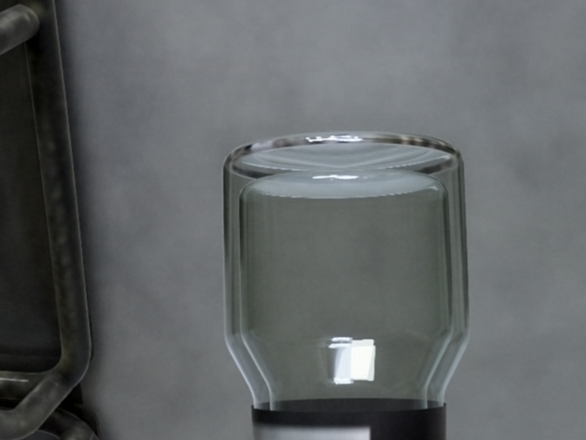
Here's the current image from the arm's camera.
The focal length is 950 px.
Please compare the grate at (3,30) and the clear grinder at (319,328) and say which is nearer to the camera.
clear grinder
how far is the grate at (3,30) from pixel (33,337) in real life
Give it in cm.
10.0
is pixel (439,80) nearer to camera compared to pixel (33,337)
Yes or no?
yes
